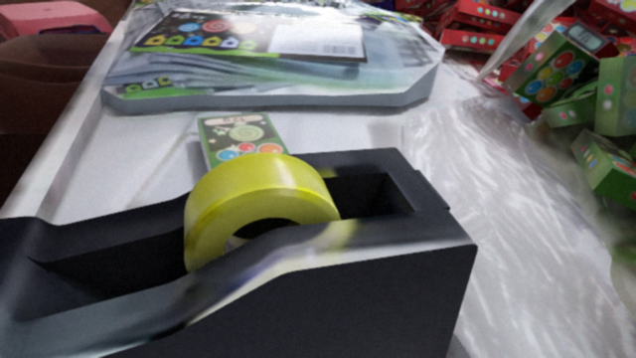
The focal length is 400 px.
Q1. What is the true 3D distance from the yellow tape roll @ x=259, y=186 to the green candy box @ x=560, y=82?
A. 28.7 cm
B. 59.1 cm
A1. A.

Q2. What is the true 3D distance from the pouch @ x=240, y=37 to the surface at x=594, y=144?
A. 12.8 cm
B. 27.9 cm
A2. B.

Q3. What is the true 3D distance from the surface at x=278, y=25 to the surface at x=28, y=61?
A. 87.8 cm
B. 56.5 cm
A3. A.

